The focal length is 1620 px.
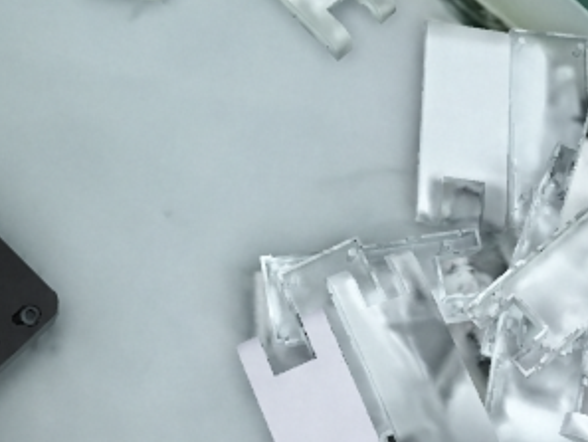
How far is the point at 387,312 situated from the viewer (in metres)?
0.71

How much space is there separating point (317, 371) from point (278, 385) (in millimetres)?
18

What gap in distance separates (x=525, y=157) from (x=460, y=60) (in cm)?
5.6

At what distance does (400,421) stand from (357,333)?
4.2cm

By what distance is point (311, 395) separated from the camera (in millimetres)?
692

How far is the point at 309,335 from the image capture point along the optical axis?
698 millimetres

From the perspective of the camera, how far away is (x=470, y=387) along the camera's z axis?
69.9 centimetres

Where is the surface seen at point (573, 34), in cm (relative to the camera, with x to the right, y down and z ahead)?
(13.7, -9.1, 79.0)

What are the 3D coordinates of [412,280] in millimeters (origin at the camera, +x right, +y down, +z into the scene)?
(52, 26, 713)

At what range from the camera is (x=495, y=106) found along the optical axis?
773 mm

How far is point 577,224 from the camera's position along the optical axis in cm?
72.9

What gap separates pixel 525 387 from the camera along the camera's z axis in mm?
722

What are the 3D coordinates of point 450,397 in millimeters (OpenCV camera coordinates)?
(67, 76, 696)

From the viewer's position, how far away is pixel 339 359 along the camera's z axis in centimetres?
69.4

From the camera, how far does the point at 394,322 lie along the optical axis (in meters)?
0.70
